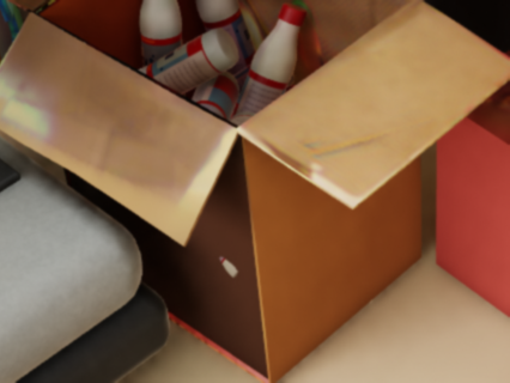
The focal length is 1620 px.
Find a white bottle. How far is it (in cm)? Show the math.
Position in the image: (194, 70)
Edges: (181, 46), (202, 83)
Size in pixels = sqrt((202 - 181)**2 + (83 - 46)**2) = 43 px
Real size ~ 3.9 cm
Depth = focal length * real size / size in pixels = 1620 * 3.9 / 43 = 146.9 cm
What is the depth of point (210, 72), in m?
1.504
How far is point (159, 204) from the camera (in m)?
1.314
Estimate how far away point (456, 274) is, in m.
1.583
